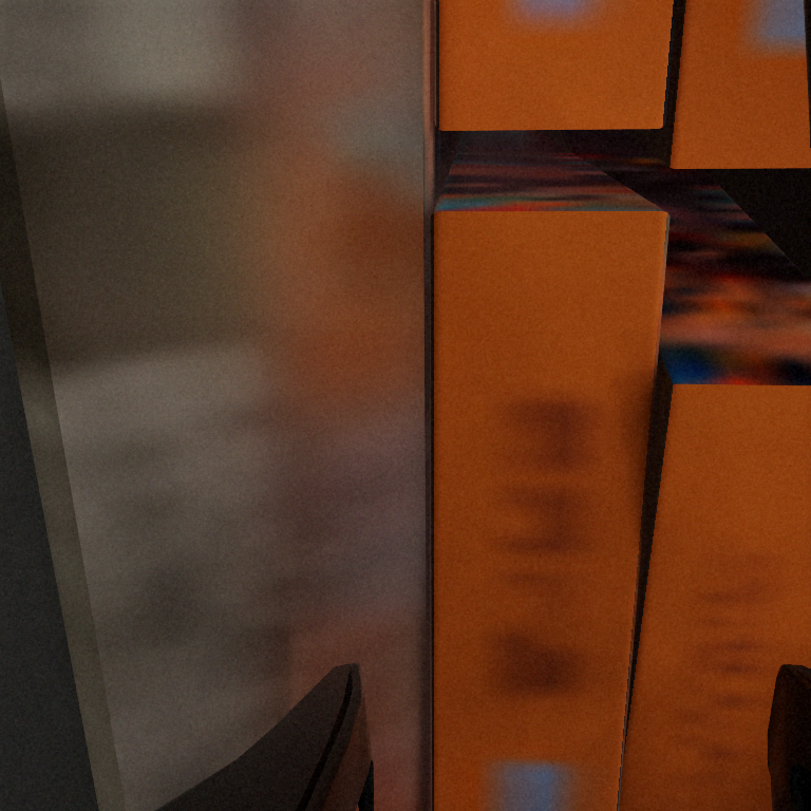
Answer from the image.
Calculate the gripper-frame translation, excluding approach, that aligns the gripper with the surface at (496, 196). Measure in cm.
1 to the left / 6 up

Is the surface at (435, 738) to your left, gripper-wise?
yes

What's the distance from my viewpoint to the boxed knife at (533, 721) in cm?
13

